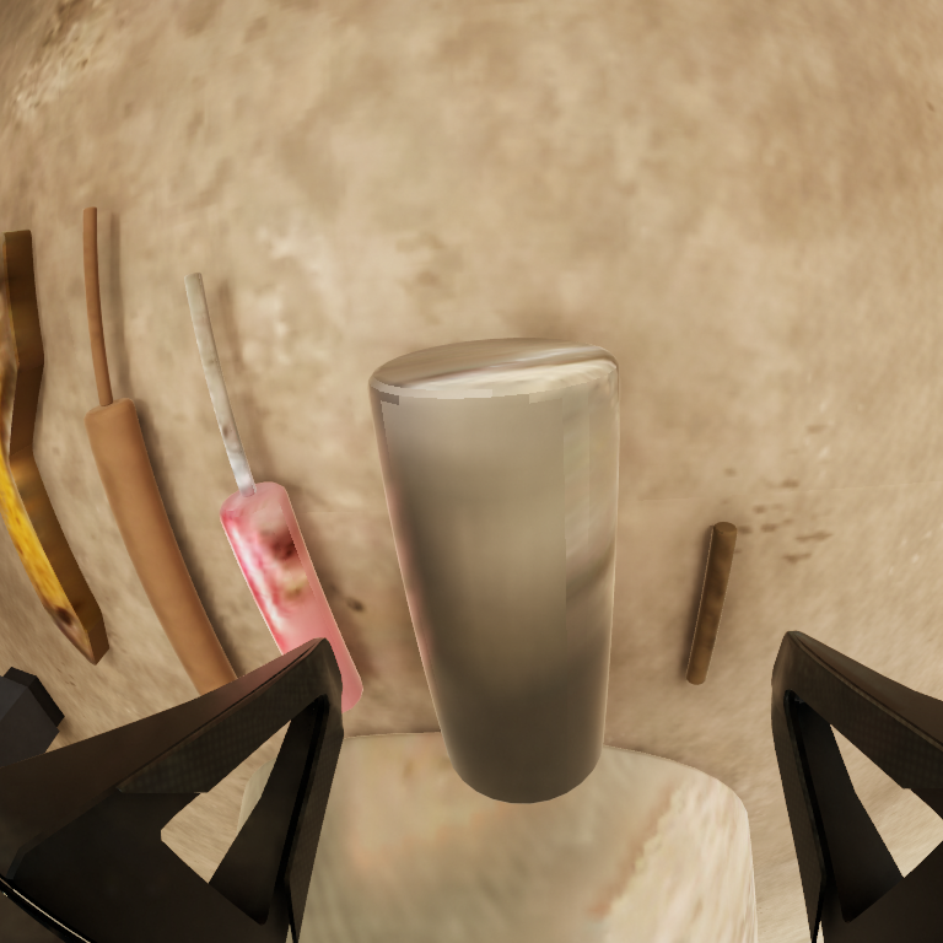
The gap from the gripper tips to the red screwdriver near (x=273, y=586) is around 87 mm.
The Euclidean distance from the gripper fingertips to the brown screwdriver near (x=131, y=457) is 138 mm.
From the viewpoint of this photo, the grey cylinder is 88 mm away.
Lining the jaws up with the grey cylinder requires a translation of 6 mm to the left and 32 mm up.
